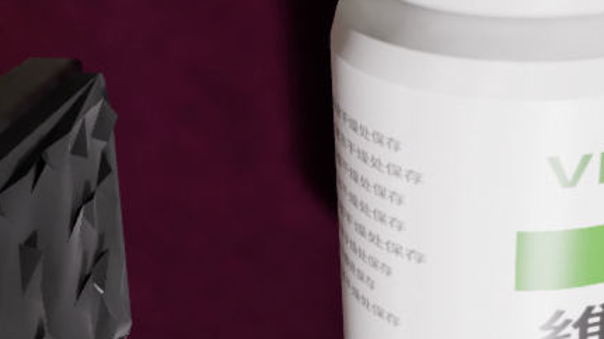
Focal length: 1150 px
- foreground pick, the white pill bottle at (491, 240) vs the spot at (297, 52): the white pill bottle at (491, 240)
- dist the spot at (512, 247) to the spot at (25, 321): 4 cm
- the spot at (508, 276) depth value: 9 cm
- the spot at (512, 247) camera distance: 9 cm
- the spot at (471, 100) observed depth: 9 cm
